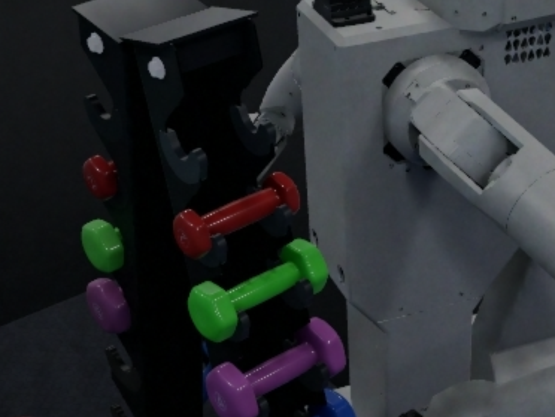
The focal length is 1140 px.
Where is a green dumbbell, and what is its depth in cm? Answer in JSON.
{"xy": [208, 301], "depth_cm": 121.3}
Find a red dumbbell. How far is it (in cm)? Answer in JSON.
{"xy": [197, 245], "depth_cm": 119.7}
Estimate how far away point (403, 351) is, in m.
1.85
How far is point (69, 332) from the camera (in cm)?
294.3
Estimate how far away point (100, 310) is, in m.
1.46
